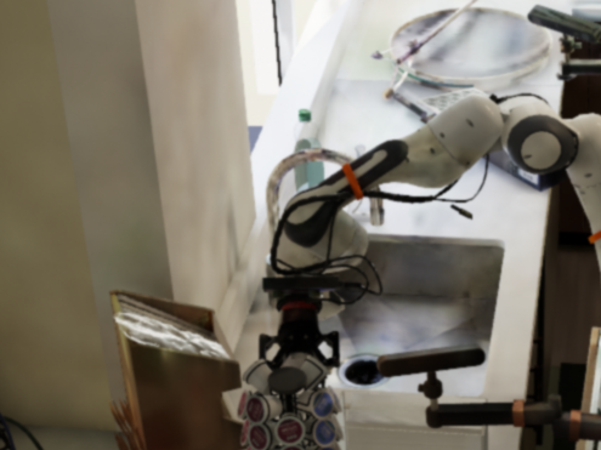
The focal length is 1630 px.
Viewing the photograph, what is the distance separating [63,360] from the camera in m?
3.085

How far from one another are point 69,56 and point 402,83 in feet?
5.623

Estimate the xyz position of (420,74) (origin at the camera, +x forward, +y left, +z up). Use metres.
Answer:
(4.254, -0.313, 0.392)

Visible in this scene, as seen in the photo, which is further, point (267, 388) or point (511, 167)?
point (511, 167)

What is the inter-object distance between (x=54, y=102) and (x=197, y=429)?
24.18 inches

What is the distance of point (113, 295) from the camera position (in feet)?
9.273

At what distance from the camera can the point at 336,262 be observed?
2917 millimetres

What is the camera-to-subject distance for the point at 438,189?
12.579 feet

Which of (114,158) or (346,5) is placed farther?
(346,5)

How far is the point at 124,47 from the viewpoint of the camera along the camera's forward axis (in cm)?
269.3

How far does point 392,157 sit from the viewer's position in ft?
9.278

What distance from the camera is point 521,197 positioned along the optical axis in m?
3.782

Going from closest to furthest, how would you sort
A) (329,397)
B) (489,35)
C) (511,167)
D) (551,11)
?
(329,397)
(551,11)
(511,167)
(489,35)

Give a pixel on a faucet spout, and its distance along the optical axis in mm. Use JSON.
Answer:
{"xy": [342, 158], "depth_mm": 3255}

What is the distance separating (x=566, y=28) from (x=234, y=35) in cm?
71.3

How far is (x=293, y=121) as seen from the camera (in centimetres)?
394.7

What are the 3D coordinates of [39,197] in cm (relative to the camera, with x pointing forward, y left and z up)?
(289.0, 46.1, 4.9)

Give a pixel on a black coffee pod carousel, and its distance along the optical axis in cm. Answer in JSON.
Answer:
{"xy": [288, 380], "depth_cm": 270.1}

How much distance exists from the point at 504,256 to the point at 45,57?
126.5cm
